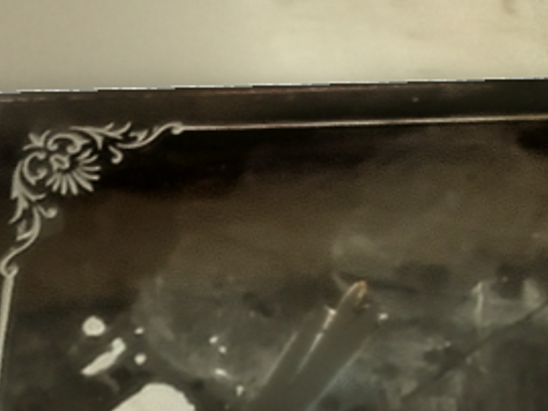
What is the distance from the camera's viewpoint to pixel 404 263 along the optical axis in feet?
0.96

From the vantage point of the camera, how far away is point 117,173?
1.043 feet

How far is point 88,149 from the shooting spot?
32.4cm

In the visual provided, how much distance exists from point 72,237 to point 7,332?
38 millimetres

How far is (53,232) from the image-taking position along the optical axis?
309 mm

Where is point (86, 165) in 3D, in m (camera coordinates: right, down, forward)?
(-0.066, -0.014, 0.320)

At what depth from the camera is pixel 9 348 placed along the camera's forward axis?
291 mm

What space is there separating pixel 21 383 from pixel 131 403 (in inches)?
1.42

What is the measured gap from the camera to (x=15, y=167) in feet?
1.06

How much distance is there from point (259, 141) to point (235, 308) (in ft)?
0.21

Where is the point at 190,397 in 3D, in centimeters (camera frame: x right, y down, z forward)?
(-2.6, 6.0, 27.9)

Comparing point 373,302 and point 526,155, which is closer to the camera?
point 373,302

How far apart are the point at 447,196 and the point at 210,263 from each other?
8.4cm

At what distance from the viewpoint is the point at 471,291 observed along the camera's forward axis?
0.29 metres

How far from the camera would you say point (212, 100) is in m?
0.33

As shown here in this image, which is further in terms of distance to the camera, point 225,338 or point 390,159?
point 390,159

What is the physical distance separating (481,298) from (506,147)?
0.06 metres

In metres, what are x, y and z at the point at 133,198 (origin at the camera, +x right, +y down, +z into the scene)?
(-0.049, -0.002, 0.313)

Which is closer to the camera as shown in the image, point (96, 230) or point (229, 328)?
point (229, 328)

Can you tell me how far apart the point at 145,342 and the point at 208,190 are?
0.06 metres

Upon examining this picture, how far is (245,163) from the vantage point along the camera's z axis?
0.32m
